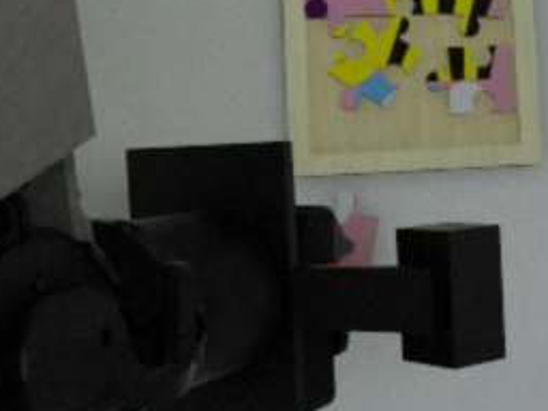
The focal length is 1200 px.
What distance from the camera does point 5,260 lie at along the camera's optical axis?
289 millimetres

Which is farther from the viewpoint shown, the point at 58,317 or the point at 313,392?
the point at 313,392

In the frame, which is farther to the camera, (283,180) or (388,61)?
(388,61)

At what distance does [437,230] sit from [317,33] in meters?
0.18

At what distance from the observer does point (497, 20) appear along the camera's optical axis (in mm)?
519

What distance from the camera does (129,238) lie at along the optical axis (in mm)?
354

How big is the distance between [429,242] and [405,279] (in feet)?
0.04

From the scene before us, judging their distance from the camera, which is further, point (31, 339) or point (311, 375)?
point (311, 375)

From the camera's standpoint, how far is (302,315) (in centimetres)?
38.4

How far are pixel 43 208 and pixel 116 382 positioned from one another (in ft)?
0.17

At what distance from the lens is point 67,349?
0.969 ft

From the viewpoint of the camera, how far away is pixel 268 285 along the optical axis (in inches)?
15.69

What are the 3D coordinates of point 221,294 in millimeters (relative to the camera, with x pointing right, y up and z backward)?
(-16, -28, -374)

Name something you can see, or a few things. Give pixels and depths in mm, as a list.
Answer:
- wooden puzzle board [386,131]: 515 mm

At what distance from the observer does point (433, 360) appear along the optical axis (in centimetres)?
36.9

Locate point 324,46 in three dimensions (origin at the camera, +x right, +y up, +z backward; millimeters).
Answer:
(22, 69, -522)

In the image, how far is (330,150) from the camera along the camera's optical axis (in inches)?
20.29

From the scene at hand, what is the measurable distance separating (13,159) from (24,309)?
3.6 cm
